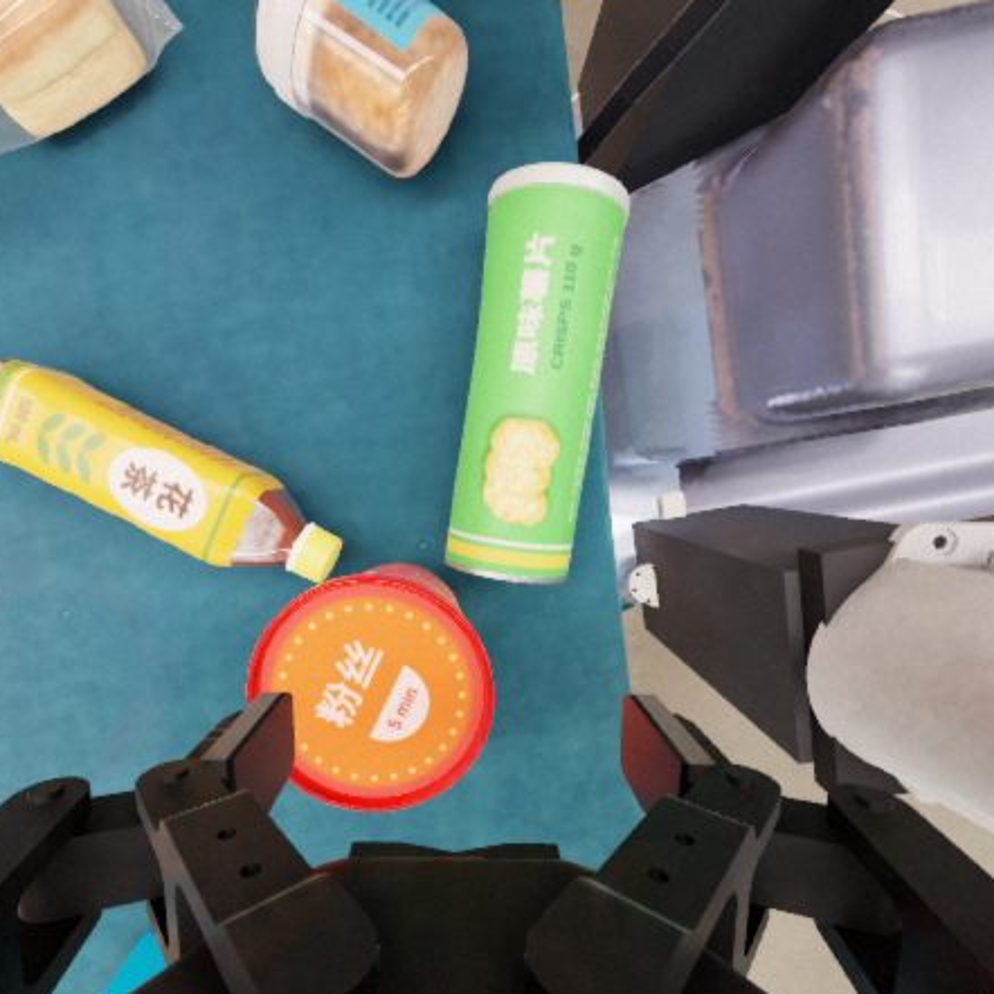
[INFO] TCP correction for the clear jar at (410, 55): 2.3 centimeters left / 25.9 centimeters up.
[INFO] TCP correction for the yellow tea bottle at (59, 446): 22.1 centimeters left / 8.0 centimeters up.
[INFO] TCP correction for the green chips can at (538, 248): 3.9 centimeters right / 17.4 centimeters up.
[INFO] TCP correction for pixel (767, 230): 22.2 centimeters right / 23.8 centimeters up.
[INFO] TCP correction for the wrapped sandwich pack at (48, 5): 20.2 centimeters left / 29.2 centimeters up.
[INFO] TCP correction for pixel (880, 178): 23.4 centimeters right / 22.7 centimeters up.
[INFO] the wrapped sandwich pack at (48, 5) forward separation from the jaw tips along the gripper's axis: 16.4 centimeters.
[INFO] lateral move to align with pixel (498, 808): 2.8 centimeters right.
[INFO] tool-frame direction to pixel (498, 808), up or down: Down.
